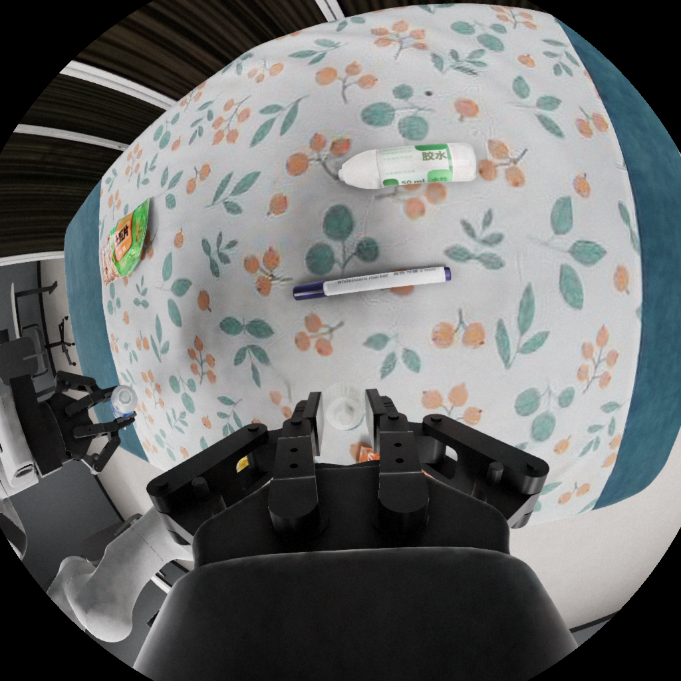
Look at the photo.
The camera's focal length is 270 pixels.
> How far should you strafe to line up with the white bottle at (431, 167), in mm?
Close to 68 millimetres right.
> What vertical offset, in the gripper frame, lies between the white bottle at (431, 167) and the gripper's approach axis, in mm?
Approximately 168 millimetres up.
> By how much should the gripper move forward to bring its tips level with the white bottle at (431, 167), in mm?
About 47 millimetres along the axis.
